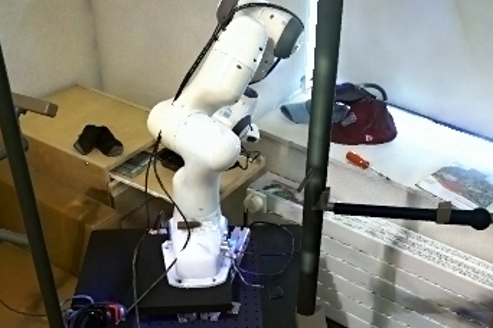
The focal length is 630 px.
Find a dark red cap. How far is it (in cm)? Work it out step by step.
Location: (359, 115)
Edges: (337, 122), (394, 122)
Size in the image = 394 - 337 = 57 px
Physical size ~ 20.5 cm
Depth = focal length * physical size / size in the image = 630 * 20.5 / 57 = 226.6 cm
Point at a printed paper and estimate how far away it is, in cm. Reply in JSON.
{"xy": [483, 184], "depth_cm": 202.7}
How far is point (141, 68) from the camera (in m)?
2.467
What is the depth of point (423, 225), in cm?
205.2
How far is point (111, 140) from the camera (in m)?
2.168
